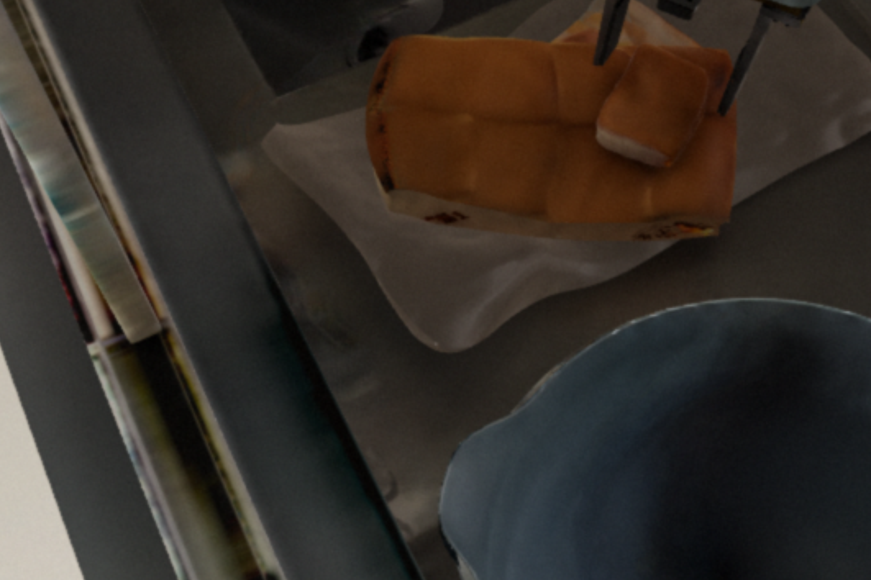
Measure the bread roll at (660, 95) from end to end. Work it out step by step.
True size ≈ 8.2 cm
Edges: (629, 157), (680, 57)
Size in the image = √((680 - 629)² + (157 - 57)²) = 112 px
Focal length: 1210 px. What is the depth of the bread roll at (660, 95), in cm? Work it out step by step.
Distance from the camera = focal length × true size / size in the image = 1210 × 8.2 / 112 = 88.6 cm
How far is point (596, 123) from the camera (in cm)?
92.8
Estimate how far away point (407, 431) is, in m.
0.927
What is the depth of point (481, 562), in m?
0.679
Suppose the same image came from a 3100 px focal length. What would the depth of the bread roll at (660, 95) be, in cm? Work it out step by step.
Distance from the camera = focal length × true size / size in the image = 3100 × 8.2 / 112 = 227.0 cm
